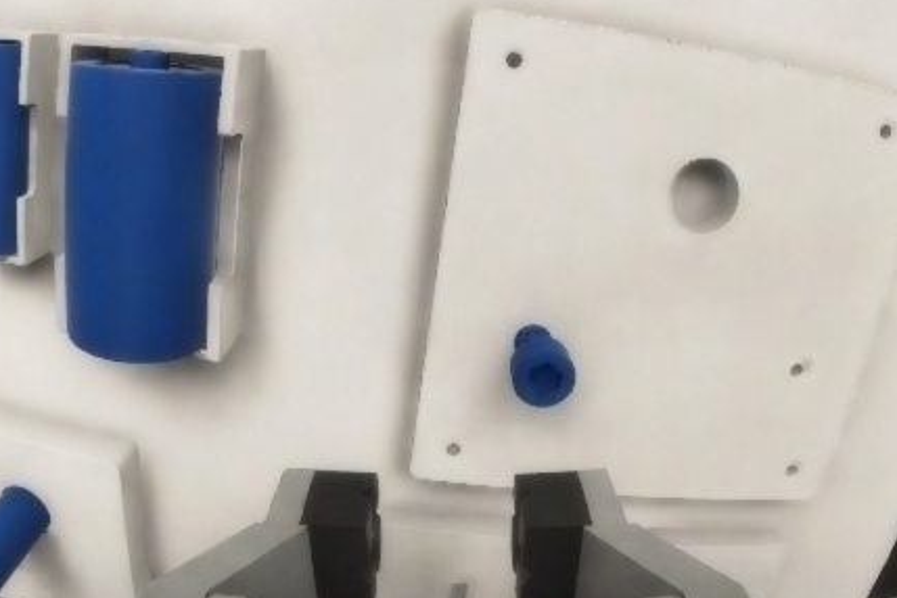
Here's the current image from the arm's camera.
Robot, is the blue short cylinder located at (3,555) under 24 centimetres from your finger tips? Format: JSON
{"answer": true}

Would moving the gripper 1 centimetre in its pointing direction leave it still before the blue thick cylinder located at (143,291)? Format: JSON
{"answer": true}

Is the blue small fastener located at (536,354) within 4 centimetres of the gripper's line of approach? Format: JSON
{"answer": true}

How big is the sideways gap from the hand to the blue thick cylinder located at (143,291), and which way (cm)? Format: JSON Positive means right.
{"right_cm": -5.8}

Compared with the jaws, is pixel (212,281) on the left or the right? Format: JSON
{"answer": "left"}

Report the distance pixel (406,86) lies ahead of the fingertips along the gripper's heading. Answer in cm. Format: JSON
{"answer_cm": 5.6}

